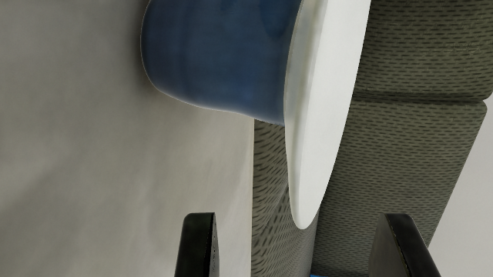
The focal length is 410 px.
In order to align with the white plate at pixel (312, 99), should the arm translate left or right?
The answer is right.

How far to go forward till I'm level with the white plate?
Around 82 millimeters forward.

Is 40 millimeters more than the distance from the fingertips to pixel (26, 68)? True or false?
false

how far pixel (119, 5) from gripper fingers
About 112 millimeters.

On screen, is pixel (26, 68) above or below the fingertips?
In the image, pixel (26, 68) is above the fingertips.

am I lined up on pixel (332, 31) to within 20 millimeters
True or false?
false

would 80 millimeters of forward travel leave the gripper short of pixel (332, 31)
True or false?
true

